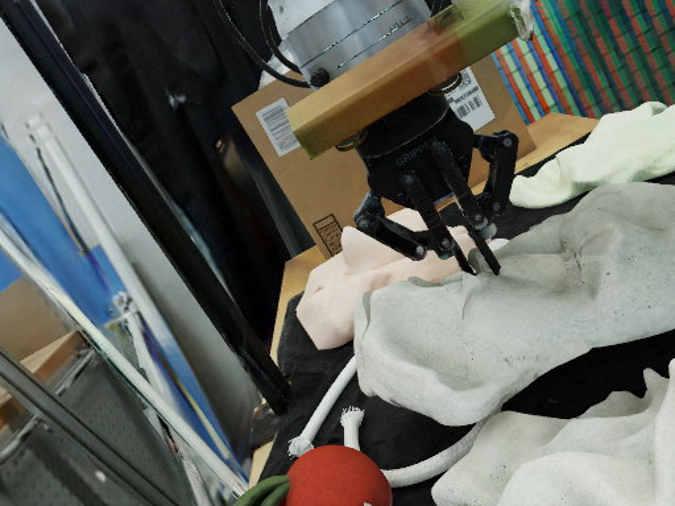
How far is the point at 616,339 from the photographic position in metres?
0.39

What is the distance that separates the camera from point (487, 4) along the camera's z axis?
1.107 ft

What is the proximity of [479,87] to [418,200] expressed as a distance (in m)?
0.60

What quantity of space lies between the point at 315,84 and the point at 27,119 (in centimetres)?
128.2

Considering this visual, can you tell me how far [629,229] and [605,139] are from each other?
0.38 m

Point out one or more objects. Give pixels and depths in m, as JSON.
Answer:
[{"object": "rail", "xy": [144, 493], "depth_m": 1.166}, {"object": "towel", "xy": [464, 352], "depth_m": 0.439}, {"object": "long white tube", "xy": [129, 373], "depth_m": 1.374}]

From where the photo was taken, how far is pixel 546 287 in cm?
43.9

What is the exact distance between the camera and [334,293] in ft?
2.43

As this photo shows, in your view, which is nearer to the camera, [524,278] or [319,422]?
[524,278]

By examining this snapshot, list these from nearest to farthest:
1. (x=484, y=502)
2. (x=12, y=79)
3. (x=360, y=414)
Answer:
(x=484, y=502)
(x=360, y=414)
(x=12, y=79)

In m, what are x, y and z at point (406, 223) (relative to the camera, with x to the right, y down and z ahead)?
(0.085, -0.037, 0.766)

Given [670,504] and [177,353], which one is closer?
[670,504]

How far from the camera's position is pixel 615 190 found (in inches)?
18.33

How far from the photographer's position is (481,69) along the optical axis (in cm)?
97.4

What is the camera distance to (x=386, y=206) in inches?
39.46

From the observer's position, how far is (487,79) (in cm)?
97.9

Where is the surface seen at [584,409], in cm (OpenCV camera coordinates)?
(16.8, 10.6, 42.5)

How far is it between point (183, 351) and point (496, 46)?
4.622 ft
